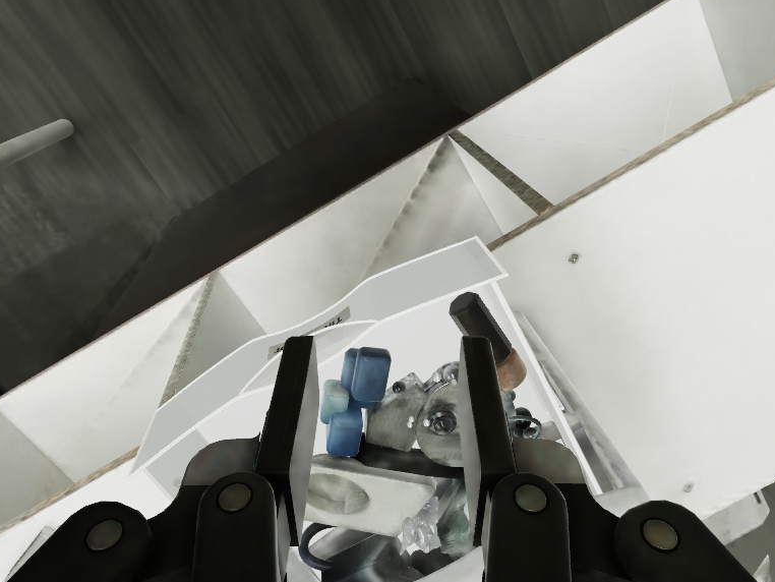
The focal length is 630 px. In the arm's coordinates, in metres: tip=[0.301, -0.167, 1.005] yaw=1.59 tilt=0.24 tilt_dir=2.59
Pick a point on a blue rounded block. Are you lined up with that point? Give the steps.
Blue rounded block: at (348, 397)
Going straight down, the gripper lands at: (318, 59)
Error right in the picture ≈ -0.004 m
Error up in the picture ≈ -0.077 m
Picture right, in the arm's axes = (cos(yaw), sin(yaw)) = (cos(1.59), sin(1.59)) = (-0.019, 1.000)
Picture up, in the arm's axes = (-sin(yaw), cos(yaw)) = (-1.000, -0.019)
Move = error right * picture right + error up * picture up = -0.004 * (-0.019, 1.000) + (-0.077) * (-1.000, -0.019) = (0.077, -0.003) m
Goal = tip + move = (0.301, -0.167) + (0.077, -0.003) = (0.378, -0.170) m
Length of the move = sqrt(0.077^2 + (-0.003)^2) = 0.077 m
Lined up (within 0.02 m)? 0.077 >= 0.02, so no
